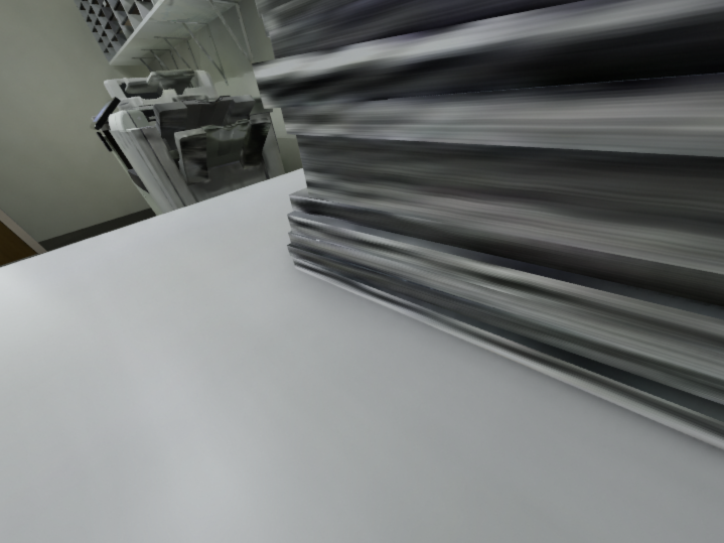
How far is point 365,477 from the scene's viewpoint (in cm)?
7.9

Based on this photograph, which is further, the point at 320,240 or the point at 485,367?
the point at 320,240

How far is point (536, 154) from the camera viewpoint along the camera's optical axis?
6.9 centimetres

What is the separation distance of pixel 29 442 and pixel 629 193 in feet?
0.776

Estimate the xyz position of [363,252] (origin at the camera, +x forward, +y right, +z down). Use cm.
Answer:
(13.0, 0.0, -1.1)

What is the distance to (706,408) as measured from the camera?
7.9 centimetres

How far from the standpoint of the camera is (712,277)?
66mm

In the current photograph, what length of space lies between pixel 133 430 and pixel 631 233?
0.194m

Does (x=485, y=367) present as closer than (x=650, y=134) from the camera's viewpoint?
No

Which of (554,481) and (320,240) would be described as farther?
(320,240)

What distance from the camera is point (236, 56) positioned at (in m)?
1.312

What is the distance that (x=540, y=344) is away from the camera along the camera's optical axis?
10.1 cm

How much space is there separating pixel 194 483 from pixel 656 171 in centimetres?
16.9

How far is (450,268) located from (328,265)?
0.079 m

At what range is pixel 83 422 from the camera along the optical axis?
9.7 cm

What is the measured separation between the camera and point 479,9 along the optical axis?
0.210 ft

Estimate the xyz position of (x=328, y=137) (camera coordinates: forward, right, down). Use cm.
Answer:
(10.8, -1.7, -6.5)
